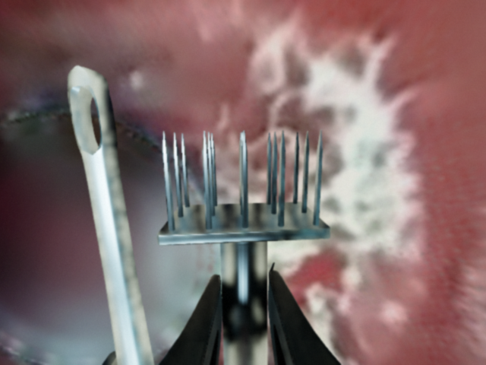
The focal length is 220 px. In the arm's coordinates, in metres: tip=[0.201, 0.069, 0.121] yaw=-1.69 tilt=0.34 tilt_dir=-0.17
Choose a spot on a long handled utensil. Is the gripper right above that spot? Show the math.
Long handled utensil: at (105, 172)
Going straight down, the gripper lands at: (243, 235)
Offset right in the picture ≈ -0.078 m
Offset up in the picture ≈ 0.046 m
Picture right, in the arm's axes = (cos(yaw), sin(yaw)) = (cos(-1.69), sin(-1.69)) = (-0.119, -0.993)
Picture up, in the arm's axes = (-sin(yaw), cos(yaw)) = (0.993, -0.119)
Move = offset right × picture right + offset up × picture up = -0.078 × (-0.119, -0.993) + 0.046 × (0.993, -0.119) = (0.055, 0.072) m
Goal = tip + move = (0.201, 0.069) + (0.055, 0.072) = (0.256, 0.141) m
Length of the move = √(0.055² + 0.072²) = 0.091 m
Lined up (within 0.02 m)? 0.091 ≥ 0.02, so no
